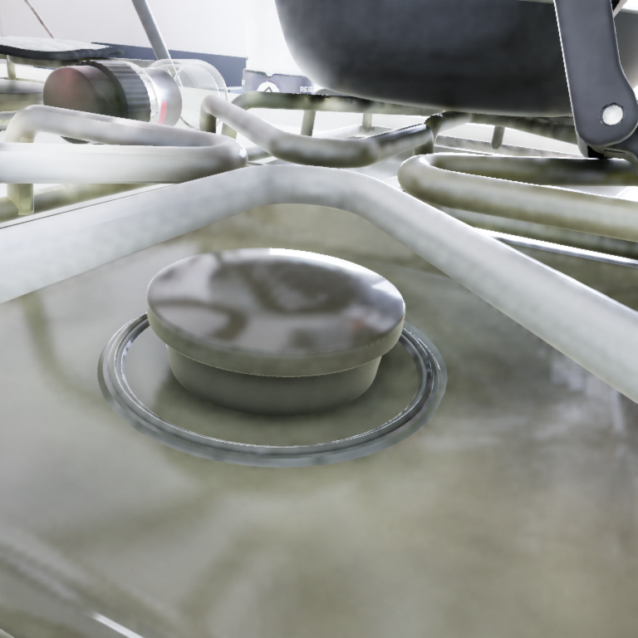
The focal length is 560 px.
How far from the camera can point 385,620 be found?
0.08 m

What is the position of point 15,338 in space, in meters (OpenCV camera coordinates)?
(-0.077, 0.005, 0.142)

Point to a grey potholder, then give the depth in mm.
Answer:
(57,51), 403 mm

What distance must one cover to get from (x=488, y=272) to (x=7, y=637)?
0.07 m

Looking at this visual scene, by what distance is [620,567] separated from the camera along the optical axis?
0.303 feet

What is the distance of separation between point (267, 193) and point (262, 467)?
2.08 inches

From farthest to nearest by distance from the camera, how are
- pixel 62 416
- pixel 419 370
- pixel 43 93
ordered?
pixel 43 93, pixel 419 370, pixel 62 416

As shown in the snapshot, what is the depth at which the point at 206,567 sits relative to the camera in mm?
86

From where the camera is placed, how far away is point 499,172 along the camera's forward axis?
5.73 inches

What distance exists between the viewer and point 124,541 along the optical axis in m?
0.09

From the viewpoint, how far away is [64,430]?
0.11 meters

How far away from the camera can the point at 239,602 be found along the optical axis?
0.08m

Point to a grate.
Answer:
[450, 223]

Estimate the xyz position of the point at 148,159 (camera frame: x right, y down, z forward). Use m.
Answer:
(-0.035, -0.033, 0.115)

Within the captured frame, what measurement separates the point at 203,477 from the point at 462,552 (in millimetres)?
47

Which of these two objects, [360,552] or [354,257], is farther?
[354,257]

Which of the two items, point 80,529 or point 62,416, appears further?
point 62,416

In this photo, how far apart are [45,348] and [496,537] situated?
112mm

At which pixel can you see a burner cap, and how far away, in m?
(311, 305), 0.127 m

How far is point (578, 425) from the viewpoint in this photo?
0.13m
